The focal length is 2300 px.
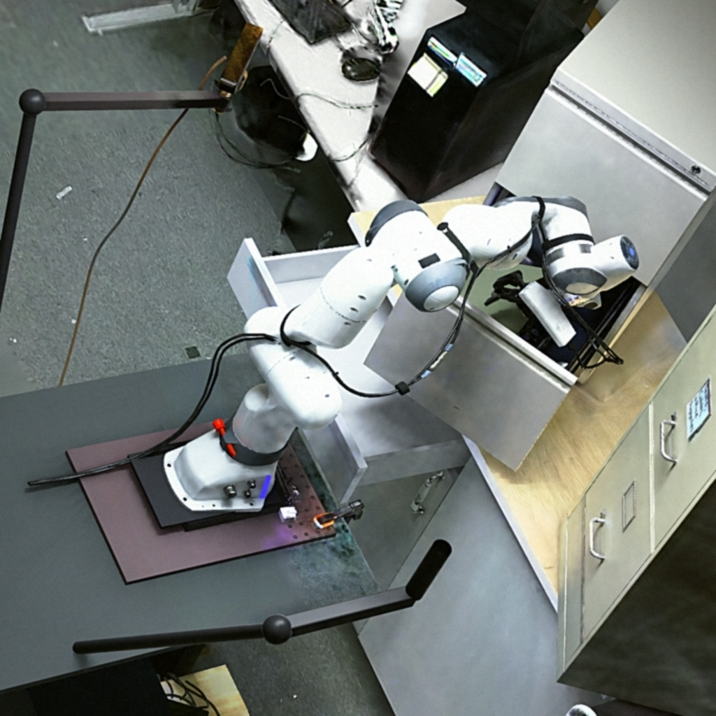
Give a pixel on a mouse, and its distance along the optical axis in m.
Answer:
(372,71), 5.490 m

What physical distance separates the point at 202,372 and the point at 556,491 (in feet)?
2.489

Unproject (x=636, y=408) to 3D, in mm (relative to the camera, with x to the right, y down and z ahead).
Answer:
(593, 108, 4893)

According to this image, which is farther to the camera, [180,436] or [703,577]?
[180,436]

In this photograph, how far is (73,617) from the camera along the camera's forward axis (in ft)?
13.678

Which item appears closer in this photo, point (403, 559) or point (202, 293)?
point (403, 559)

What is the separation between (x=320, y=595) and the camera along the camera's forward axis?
4.385 m

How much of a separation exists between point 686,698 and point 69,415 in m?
1.302

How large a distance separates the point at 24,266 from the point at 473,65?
1.370 meters

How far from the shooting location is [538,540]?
179.99 inches

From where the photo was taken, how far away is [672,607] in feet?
13.644

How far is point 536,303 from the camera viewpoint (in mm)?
4392

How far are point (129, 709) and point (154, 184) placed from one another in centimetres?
193.4

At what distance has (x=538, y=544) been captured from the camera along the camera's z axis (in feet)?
14.982

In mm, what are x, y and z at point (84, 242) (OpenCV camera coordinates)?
(-697, -294, 5869)

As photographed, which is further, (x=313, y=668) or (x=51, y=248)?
(x=51, y=248)

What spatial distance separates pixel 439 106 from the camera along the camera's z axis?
200.96 inches

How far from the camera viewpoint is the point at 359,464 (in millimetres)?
4581
